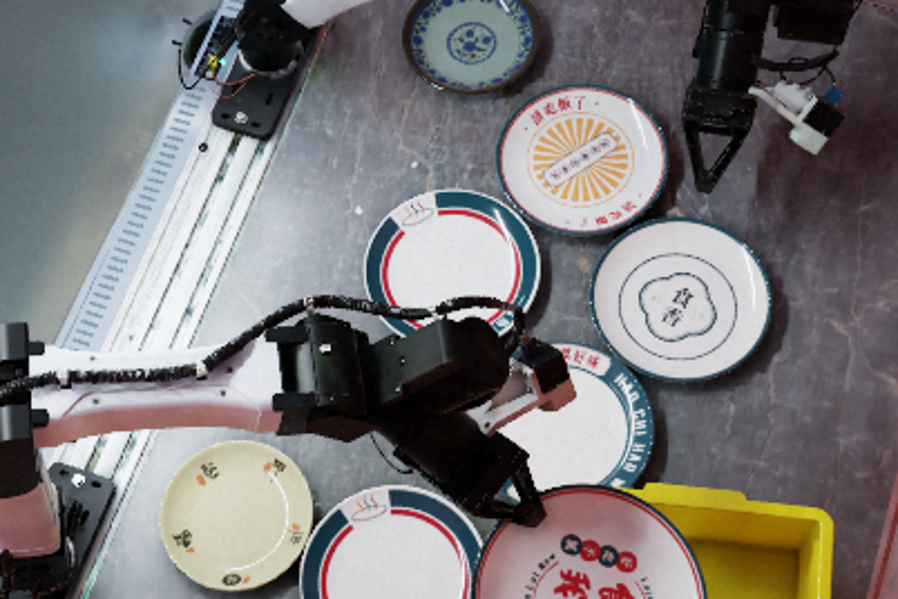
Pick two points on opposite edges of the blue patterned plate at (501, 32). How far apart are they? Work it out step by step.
True size ≈ 15.1 cm
Opposite edges: (402, 39), (540, 39)
Size in the image = 540 − 402 = 138 px
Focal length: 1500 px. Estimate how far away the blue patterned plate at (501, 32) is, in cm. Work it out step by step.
Depth = focal length × true size ÷ size in the image = 1500 × 15.1 ÷ 138 = 164.1 cm
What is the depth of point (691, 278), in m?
1.52
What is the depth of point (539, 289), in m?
1.54
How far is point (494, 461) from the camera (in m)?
1.16
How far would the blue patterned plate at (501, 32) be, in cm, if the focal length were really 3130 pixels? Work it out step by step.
Depth = focal length × true size ÷ size in the image = 3130 × 15.1 ÷ 138 = 342.5 cm
